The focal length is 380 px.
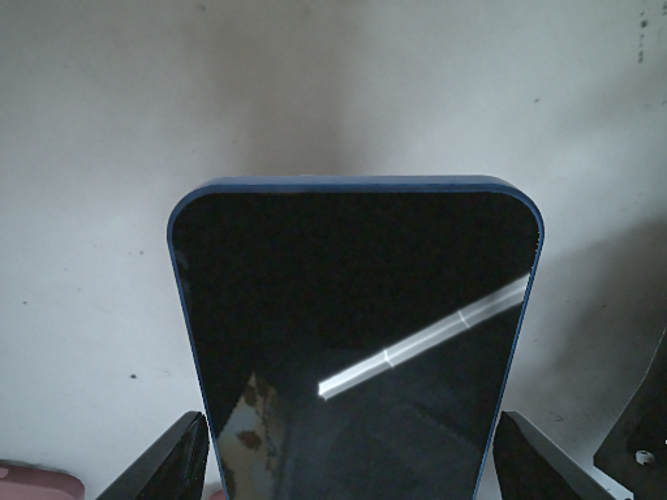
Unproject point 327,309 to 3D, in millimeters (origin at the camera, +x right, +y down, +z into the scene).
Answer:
(-1, 12, 78)

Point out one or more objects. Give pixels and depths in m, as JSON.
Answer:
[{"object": "black phone", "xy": [362, 360], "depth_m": 0.084}]

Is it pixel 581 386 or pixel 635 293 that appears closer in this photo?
pixel 635 293

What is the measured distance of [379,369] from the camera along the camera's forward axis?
86 millimetres

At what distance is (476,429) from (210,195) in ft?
0.27

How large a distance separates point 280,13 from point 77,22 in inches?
2.57

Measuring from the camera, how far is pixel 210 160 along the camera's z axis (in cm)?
14.4

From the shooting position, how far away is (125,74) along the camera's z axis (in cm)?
12.9

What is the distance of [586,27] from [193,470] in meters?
0.17

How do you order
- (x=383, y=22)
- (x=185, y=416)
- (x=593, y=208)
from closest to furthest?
(x=185, y=416), (x=383, y=22), (x=593, y=208)

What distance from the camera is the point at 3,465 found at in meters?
0.23

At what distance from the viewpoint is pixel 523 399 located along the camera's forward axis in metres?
0.21

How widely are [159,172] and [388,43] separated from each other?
0.10 metres

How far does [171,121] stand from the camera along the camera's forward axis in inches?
5.39

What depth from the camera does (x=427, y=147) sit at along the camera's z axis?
0.467ft

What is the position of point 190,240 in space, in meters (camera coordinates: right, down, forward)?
(-0.027, -0.002, 0.072)

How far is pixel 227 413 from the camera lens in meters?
0.09

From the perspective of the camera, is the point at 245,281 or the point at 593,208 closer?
the point at 245,281
